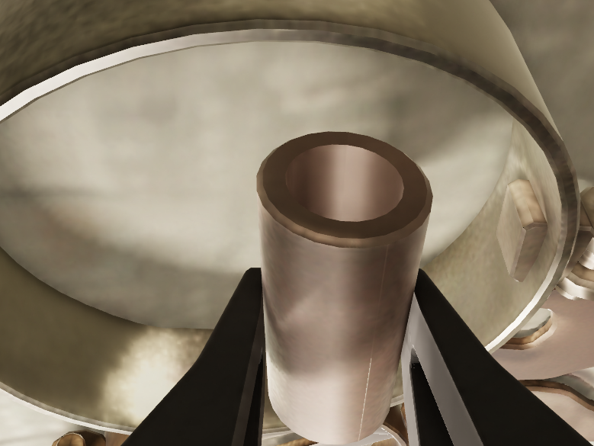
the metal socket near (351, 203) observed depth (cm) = 12.4
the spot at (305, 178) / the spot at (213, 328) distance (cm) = 10.6
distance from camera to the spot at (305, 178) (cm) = 11.8
